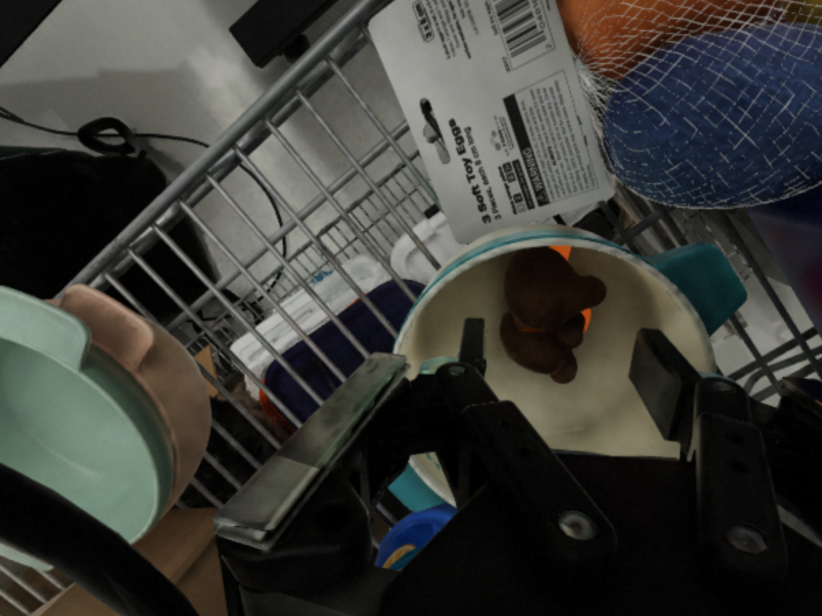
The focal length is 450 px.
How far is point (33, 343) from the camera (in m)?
0.163
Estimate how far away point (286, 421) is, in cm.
70.9
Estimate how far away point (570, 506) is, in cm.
7.2
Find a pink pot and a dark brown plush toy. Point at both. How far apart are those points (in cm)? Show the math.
Pink pot: at (172, 377), depth ≈ 19.9 cm
Dark brown plush toy: at (533, 298), depth ≈ 18.2 cm
Difference across the image ≈ 16.1 cm
Depth difference = 19.9 − 18.2 = 1.7 cm
Straight-line distance = √(difference across the image² + depth difference²) = √(16.1² + 1.7²) = 16.2 cm
